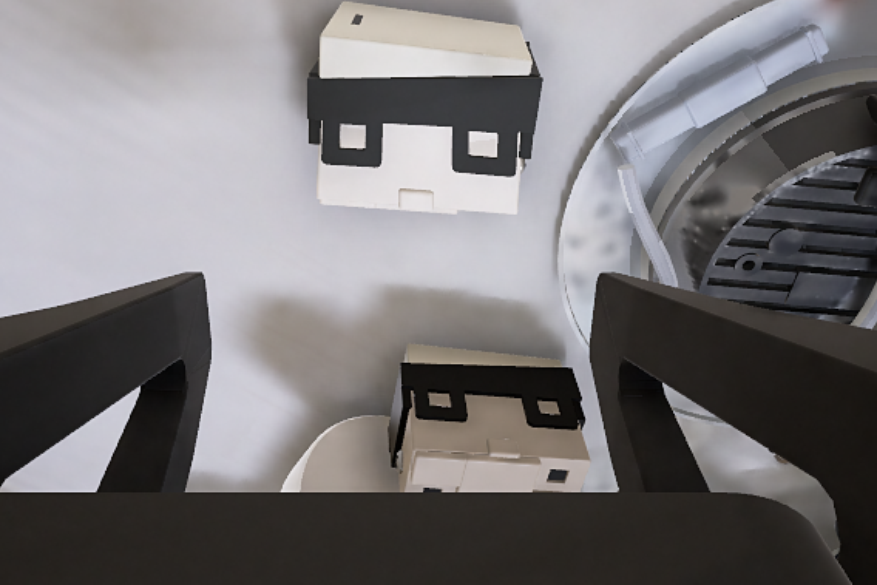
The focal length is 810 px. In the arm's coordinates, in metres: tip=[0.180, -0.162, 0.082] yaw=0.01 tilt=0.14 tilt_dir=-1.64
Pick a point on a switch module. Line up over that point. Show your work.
Switch module: pixel (400, 127)
Spot straight below the gripper: (400, 176)
Gap right in the picture ≈ 0.000 m
Gap up in the picture ≈ 0.010 m
Picture right, in the arm's axes = (cos(yaw), sin(yaw)) = (cos(0.01), sin(0.01)) = (1.000, 0.010)
Picture up, in the arm's axes = (-sin(yaw), cos(yaw)) = (-0.010, 1.000)
Move = gap right × picture right + gap up × picture up = 0.000 × (1.000, 0.010) + 0.010 × (-0.010, 1.000) = (0.000, 0.010) m
New position = tip + move = (0.180, -0.162) + (0.000, 0.010) = (0.180, -0.152) m
Length of the move = √(0.000² + 0.010²) = 0.010 m
Already lined up (within 0.02 m)? 0.010 < 0.02, so yes
